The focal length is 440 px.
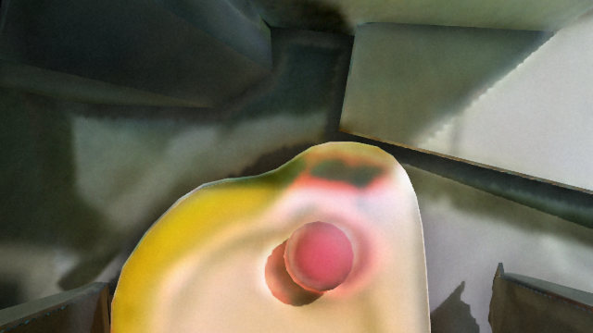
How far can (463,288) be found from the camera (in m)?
0.102

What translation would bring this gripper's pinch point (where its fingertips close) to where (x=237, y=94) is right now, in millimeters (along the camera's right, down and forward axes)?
(-16, -46, 14)

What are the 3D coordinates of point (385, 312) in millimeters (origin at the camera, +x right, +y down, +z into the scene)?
(15, 24, 72)

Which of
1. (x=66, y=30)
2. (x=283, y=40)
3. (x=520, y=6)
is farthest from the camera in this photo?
(x=283, y=40)

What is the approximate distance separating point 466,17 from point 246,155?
0.058m

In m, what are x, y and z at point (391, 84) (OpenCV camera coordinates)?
(0.022, -0.019, 0.103)

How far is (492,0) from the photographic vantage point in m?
0.090

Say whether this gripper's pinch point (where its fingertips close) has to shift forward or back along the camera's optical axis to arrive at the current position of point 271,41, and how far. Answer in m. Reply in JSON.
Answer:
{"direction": "forward", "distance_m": 0.018}

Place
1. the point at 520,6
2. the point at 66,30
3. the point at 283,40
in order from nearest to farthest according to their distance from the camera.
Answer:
the point at 66,30, the point at 520,6, the point at 283,40

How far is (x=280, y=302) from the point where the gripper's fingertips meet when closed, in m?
0.023

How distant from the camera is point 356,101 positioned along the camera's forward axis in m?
0.104

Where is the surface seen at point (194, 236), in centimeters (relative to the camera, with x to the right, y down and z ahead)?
(-1.7, 1.2, 7.4)

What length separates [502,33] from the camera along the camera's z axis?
101 mm

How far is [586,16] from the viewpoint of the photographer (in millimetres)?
99

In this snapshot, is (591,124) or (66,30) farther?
(591,124)

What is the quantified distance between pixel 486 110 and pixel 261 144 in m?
0.053

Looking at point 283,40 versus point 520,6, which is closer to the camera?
point 520,6

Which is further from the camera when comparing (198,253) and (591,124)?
(591,124)

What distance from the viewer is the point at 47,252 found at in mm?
99

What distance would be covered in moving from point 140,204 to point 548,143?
0.094 m

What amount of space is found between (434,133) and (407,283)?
4.2cm

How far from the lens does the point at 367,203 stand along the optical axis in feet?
0.251

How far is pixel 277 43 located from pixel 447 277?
0.070 metres

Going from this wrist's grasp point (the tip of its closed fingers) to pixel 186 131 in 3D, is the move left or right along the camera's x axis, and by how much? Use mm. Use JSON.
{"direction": "left", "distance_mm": 28}

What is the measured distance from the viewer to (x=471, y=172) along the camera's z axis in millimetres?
107

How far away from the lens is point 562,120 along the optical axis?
99 millimetres

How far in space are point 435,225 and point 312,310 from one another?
45mm
